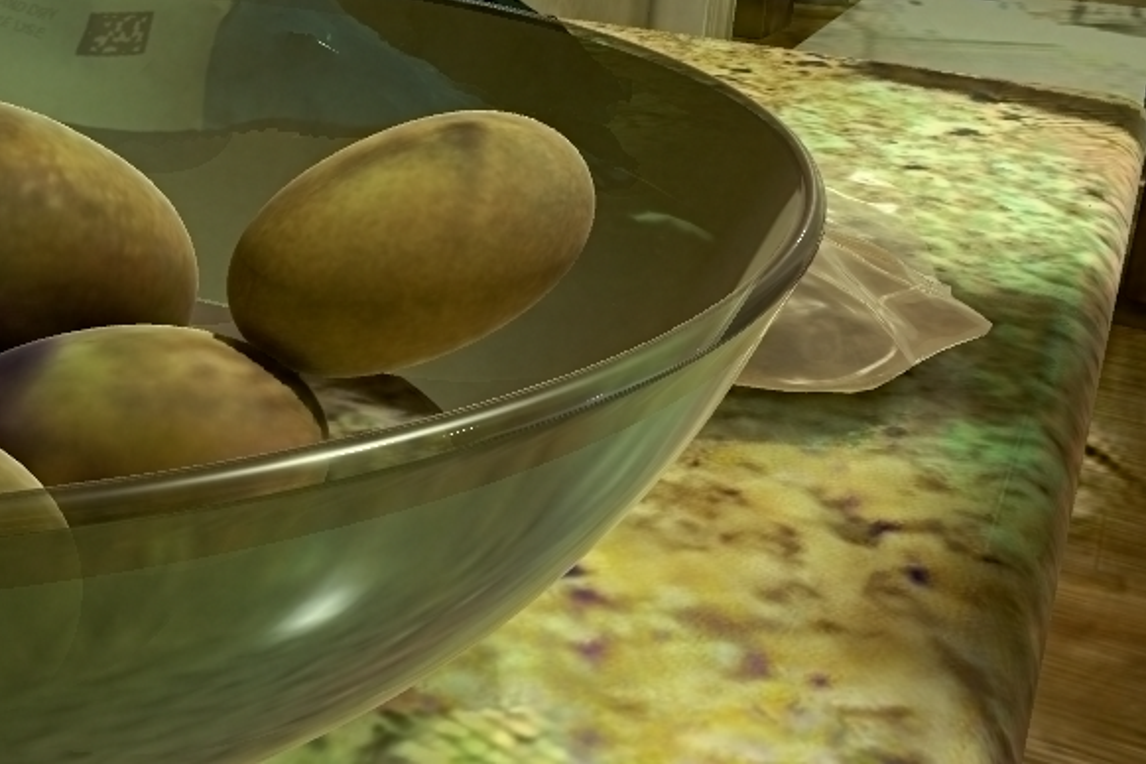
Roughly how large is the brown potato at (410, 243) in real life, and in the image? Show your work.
Physical size ≈ 7.3 cm
Edges: (238, 330), (582, 158)
Size in the image = √((582 − 238)² + (330 − 158)²) = 385 px
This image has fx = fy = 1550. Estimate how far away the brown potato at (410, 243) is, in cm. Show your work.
Distance = focal length × physical size / size in the image = 1550 × 7.3 / 385 = 29.4 cm
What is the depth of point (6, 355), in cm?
29.1
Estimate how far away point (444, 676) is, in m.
0.28
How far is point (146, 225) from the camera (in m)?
0.31
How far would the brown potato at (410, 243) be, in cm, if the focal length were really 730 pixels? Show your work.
Distance = focal length × physical size / size in the image = 730 × 7.3 / 385 = 13.8 cm
